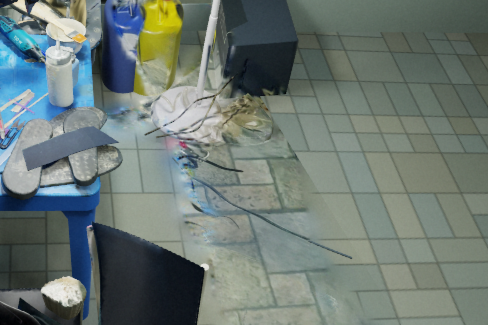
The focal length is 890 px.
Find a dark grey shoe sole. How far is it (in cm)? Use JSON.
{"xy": [86, 161], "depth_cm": 213.6}
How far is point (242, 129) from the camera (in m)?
3.036
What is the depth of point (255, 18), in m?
3.218
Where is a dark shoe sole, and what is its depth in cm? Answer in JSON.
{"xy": [32, 133], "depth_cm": 218.0}
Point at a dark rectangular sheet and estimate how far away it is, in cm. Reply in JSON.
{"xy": [44, 148], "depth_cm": 214.2}
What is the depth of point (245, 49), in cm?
310.0
